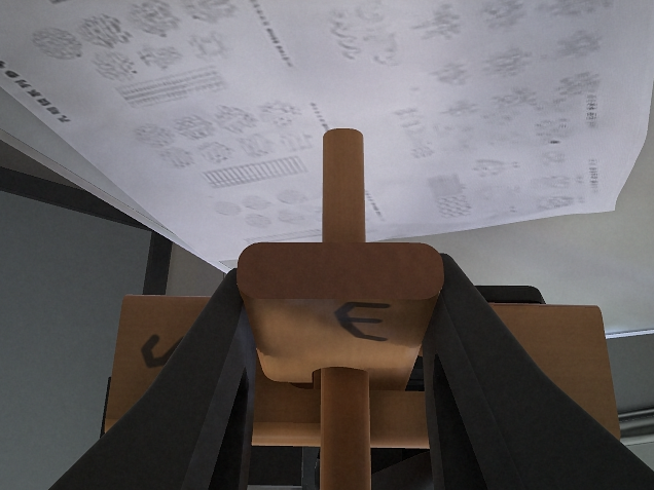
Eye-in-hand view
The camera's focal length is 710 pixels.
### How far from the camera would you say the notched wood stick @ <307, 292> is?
approximately 94mm

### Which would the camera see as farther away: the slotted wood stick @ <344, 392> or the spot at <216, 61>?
the spot at <216, 61>

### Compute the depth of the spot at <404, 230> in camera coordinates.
approximately 457mm

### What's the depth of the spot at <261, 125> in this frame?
approximately 357mm

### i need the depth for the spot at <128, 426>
approximately 72mm

